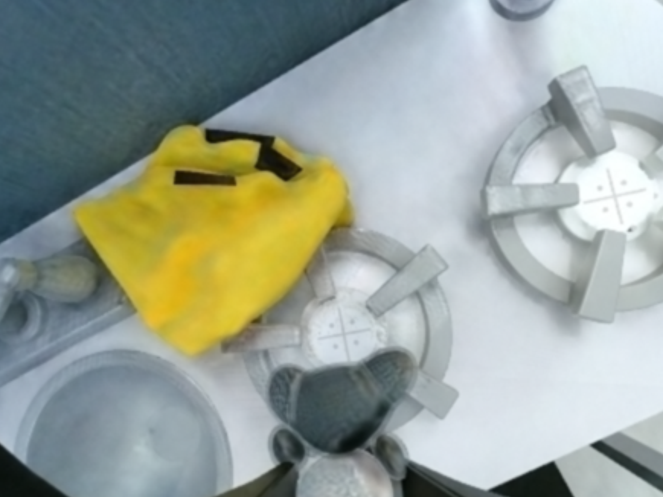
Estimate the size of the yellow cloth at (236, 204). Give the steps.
Real size ≈ 13.6 cm
Edges: (128, 294), (301, 152)
Size in the image = √((301 − 128)² + (294 − 152)²) = 224 px
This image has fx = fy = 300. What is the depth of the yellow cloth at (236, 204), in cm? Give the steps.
Distance from the camera = focal length × real size / size in the image = 300 × 13.6 / 224 = 18.2 cm
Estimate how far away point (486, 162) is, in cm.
19.1
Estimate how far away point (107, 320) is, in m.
0.20
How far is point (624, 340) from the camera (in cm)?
17.8
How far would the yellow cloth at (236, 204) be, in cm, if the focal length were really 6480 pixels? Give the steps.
Distance from the camera = focal length × real size / size in the image = 6480 × 13.6 / 224 = 393.4 cm
